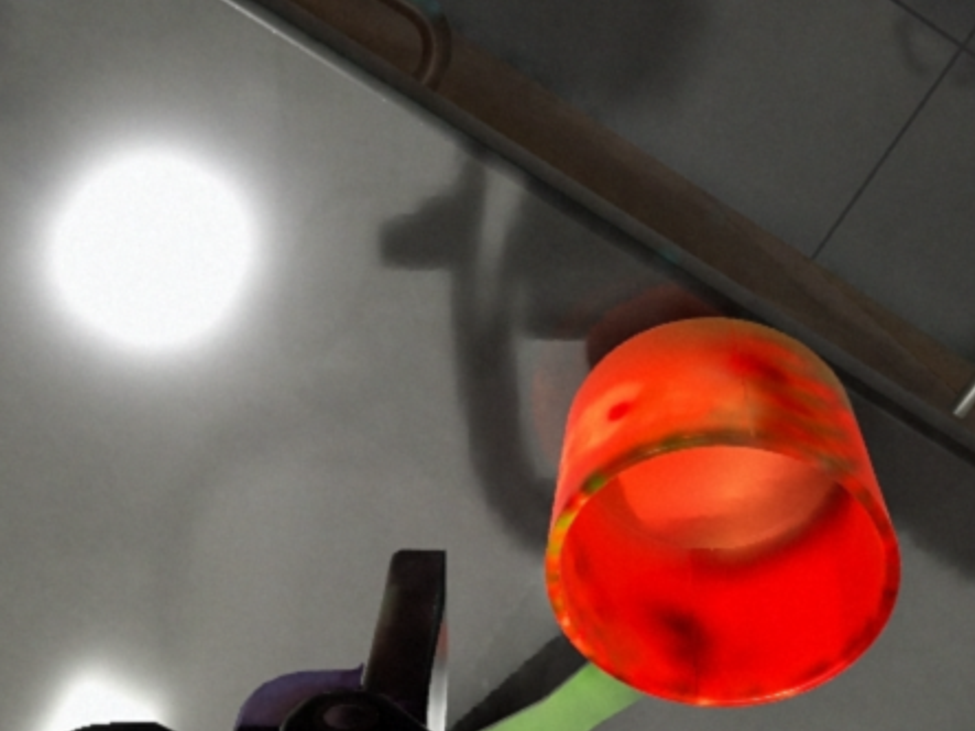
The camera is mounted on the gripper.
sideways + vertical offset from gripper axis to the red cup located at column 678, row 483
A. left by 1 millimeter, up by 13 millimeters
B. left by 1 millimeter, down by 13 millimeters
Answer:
B
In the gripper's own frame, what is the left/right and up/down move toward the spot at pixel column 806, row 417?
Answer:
Right by 13 millimeters, up by 13 millimeters.
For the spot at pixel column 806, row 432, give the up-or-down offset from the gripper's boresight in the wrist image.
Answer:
Up by 13 millimeters.
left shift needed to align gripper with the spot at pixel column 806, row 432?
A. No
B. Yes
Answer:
A
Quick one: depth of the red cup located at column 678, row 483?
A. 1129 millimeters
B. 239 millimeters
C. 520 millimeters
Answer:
B
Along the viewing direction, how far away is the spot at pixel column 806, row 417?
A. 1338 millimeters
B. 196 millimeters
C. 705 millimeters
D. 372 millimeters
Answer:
B
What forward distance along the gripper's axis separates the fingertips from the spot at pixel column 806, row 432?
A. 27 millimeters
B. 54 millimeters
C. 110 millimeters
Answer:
A
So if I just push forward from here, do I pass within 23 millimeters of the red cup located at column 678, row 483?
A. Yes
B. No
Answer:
A
